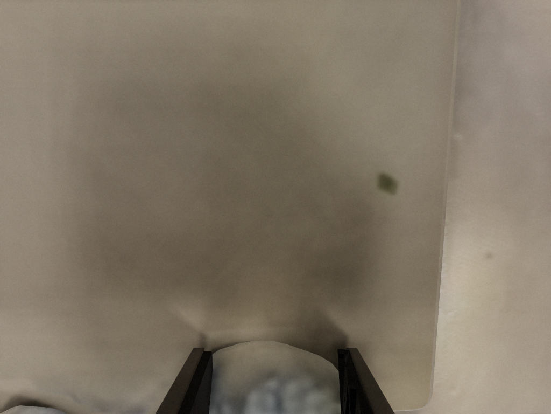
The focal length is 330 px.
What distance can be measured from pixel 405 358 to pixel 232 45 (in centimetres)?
12.3

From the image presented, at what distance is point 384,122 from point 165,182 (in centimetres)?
7.2

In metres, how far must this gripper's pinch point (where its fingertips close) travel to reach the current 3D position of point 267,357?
0.007

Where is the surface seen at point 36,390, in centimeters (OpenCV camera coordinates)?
(-9.1, 7.0, 12.5)

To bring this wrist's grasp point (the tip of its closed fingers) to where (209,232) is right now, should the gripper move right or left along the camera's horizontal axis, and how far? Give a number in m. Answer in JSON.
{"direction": "left", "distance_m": 0.022}

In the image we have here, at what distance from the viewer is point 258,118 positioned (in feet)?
0.33

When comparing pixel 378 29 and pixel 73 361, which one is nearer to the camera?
pixel 378 29

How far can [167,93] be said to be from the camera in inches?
3.93

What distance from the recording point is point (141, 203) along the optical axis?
10.8 centimetres

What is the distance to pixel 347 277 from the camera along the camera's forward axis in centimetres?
11.4

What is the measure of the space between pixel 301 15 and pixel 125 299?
4.31 inches

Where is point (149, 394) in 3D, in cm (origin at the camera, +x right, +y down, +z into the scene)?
(-4.8, 7.2, 12.5)

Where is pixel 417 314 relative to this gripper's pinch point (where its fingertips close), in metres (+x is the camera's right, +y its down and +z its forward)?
(0.051, -0.021, 0.002)

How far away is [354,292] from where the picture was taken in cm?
11.6

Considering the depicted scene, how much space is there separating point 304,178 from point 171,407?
0.07 m

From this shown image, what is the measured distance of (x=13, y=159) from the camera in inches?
4.11

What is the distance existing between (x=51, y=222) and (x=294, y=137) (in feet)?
0.28

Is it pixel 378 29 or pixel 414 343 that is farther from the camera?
pixel 414 343

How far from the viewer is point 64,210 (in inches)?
4.26

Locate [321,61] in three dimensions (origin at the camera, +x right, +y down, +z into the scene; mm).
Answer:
(14, -44, 98)

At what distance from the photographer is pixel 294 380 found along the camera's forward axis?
0.11m

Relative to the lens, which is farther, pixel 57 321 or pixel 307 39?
pixel 57 321

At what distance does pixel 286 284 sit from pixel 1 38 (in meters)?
0.12

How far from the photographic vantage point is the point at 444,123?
4.02 inches
